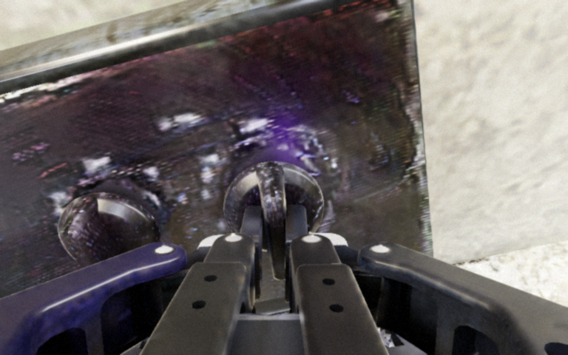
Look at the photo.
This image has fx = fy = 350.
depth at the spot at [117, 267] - 84 millimeters
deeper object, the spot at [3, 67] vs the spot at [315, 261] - The spot at [3, 67]
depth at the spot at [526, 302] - 68 millimeters
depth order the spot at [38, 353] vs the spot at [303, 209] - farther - The spot at [303, 209]
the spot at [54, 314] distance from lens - 69 millimeters
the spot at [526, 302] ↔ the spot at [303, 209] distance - 80 millimeters
